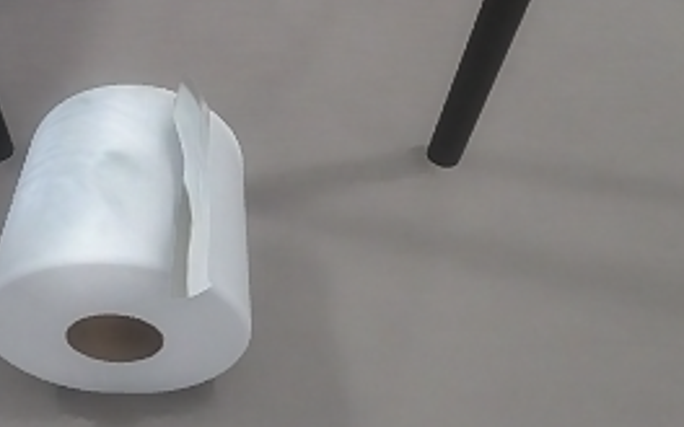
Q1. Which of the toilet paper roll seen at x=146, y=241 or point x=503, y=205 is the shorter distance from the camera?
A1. The toilet paper roll seen at x=146, y=241

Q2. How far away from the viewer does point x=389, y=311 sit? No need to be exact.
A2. 13 inches

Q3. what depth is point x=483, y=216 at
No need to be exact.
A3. 15 inches

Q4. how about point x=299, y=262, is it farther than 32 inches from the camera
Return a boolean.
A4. False

